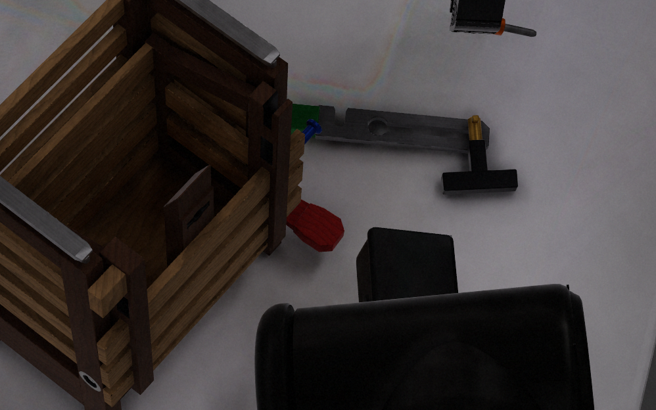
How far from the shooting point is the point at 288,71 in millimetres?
1400

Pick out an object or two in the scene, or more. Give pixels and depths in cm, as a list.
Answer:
- handle (492, 183): 135.6 cm
- wedge (302, 222): 131.1 cm
- long flat bar (359, 119): 137.7 cm
- slatted wooden container (153, 289): 117.0 cm

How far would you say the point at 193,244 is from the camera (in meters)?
1.18

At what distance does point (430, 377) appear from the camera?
825 mm

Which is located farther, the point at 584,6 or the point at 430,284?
the point at 584,6

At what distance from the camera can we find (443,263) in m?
1.05

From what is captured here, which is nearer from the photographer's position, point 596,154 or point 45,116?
point 45,116

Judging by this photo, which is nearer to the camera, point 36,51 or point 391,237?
point 391,237

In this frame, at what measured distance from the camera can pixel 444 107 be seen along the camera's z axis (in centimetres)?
139.2

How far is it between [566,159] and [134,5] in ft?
1.08

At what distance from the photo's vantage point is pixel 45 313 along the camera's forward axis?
1.20m

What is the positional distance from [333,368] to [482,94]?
58.1cm

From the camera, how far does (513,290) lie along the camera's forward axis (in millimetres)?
860

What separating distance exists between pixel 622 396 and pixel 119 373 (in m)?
0.31

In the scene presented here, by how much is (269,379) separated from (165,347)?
16.12 inches

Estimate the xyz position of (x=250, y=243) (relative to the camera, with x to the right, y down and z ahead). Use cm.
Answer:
(-4.4, 2.2, 125.5)

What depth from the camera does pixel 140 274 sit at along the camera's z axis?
43.84 inches

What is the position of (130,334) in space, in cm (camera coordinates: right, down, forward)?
(-10.4, 6.8, 117.0)
